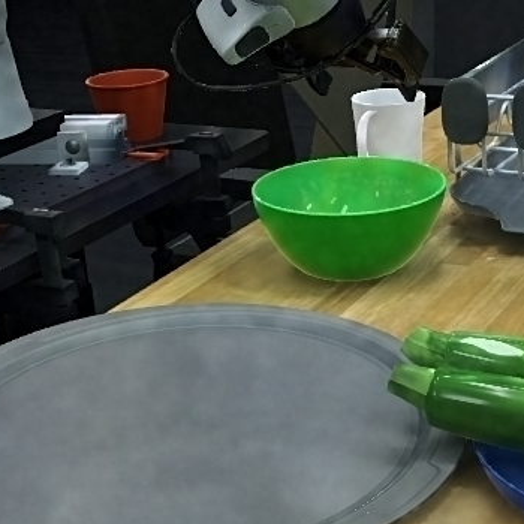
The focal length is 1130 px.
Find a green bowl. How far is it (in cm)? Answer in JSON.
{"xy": [355, 208], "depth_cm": 98.8}
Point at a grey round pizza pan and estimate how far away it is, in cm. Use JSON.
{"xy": [119, 407], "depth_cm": 72.8}
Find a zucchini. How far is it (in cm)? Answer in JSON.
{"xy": [523, 401], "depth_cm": 60.1}
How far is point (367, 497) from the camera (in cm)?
61.1
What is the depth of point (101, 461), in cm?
66.7
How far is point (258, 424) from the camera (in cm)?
69.5
